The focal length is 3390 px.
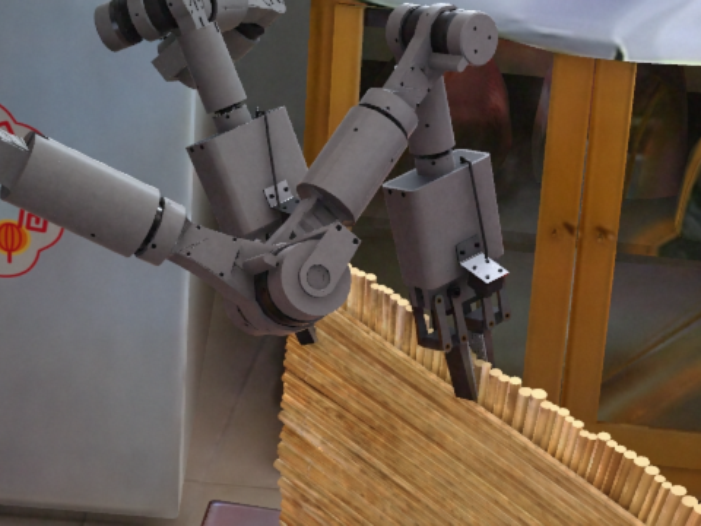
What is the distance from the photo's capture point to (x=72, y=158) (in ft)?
8.675

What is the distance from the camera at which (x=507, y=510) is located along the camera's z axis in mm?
3024

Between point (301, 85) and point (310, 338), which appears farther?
point (301, 85)

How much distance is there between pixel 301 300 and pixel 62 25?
3.822 ft

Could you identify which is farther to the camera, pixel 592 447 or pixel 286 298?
pixel 592 447

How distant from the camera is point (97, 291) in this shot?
12.962ft

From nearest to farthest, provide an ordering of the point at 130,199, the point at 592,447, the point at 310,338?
the point at 130,199 < the point at 592,447 < the point at 310,338

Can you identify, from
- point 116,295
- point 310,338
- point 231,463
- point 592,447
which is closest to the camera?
point 592,447

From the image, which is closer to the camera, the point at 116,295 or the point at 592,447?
the point at 592,447

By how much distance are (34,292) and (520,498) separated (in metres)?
1.101

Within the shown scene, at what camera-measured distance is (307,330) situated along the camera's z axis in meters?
3.137

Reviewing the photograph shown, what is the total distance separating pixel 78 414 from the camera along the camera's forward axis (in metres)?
4.053

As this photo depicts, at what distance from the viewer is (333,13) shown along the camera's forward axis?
3.883 m

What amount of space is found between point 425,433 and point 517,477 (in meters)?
0.120

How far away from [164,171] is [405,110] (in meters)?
1.065

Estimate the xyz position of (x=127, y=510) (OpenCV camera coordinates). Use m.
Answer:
(-0.271, 0.302, 4.130)

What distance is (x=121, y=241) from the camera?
266.1cm

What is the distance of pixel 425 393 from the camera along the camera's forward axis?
305.1cm

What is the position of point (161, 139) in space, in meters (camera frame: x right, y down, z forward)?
(-0.214, -0.139, 3.828)

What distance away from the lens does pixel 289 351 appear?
10.458ft

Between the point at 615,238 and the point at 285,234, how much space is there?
4.224 feet

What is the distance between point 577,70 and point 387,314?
890mm

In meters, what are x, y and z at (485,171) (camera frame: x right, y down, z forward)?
(0.118, -0.080, 2.951)
